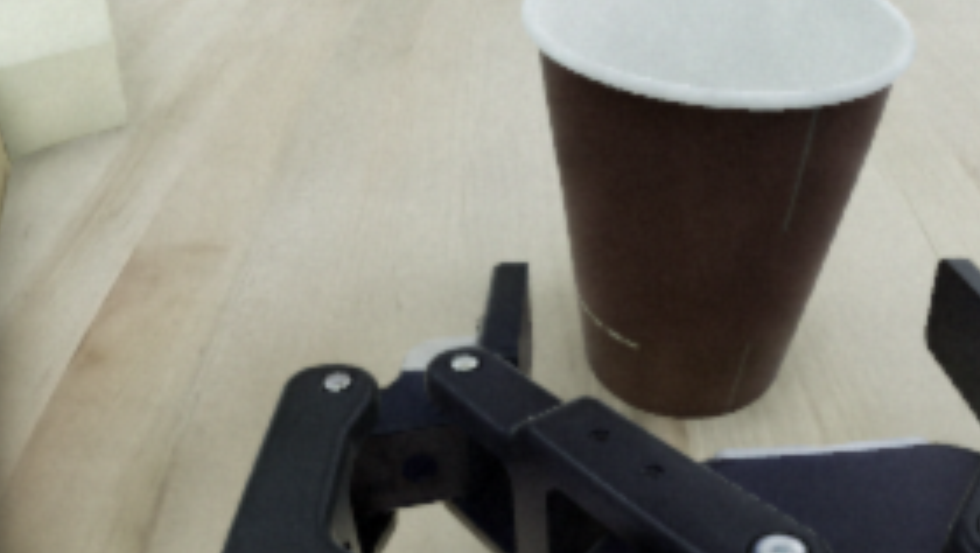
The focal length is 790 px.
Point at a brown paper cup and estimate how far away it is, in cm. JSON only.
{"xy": [712, 106], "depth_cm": 14.3}
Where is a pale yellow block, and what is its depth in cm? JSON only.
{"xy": [26, 40], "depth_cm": 30.1}
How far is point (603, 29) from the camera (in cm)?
21.0
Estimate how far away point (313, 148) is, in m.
0.322
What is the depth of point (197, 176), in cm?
30.2
